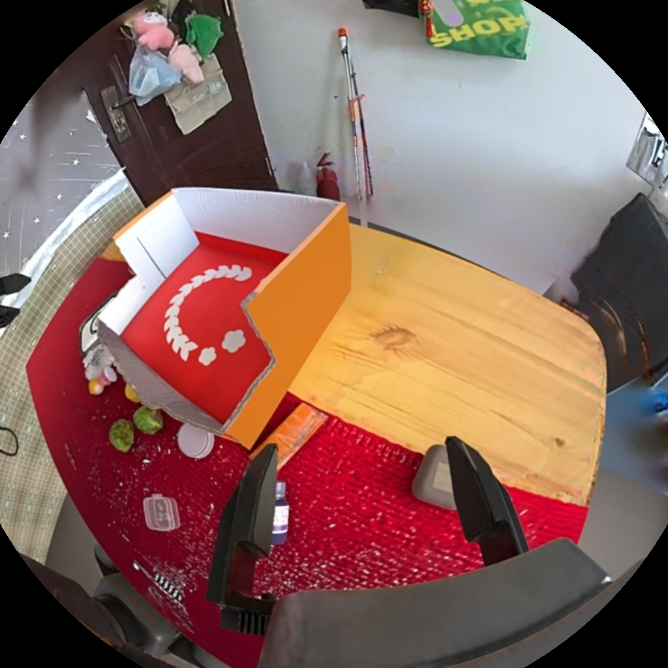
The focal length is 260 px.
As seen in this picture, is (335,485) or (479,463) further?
(335,485)

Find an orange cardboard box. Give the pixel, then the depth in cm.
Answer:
(246, 270), 34.3 cm

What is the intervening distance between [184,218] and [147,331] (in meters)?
0.187

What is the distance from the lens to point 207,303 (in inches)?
12.56

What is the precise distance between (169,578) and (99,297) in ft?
1.631

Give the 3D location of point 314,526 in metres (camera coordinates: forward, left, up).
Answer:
(0.189, 0.017, -0.168)

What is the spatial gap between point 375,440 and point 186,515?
209 millimetres

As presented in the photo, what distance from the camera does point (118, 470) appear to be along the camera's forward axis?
0.716ft

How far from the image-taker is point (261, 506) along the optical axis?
8.2 cm

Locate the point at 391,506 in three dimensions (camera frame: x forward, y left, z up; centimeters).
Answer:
(19.2, -4.9, -14.9)

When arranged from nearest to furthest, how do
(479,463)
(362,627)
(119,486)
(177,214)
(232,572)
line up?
(362,627) → (232,572) → (479,463) → (119,486) → (177,214)

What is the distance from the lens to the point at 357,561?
16.8 cm

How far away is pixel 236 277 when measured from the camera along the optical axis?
0.338 metres

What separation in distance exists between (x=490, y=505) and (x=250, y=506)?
0.288 feet

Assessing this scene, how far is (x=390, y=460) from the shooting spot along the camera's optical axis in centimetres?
21.3

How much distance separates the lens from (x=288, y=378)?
0.246 meters

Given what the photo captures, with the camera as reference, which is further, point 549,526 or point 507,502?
point 549,526

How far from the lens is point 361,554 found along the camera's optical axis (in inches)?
6.75
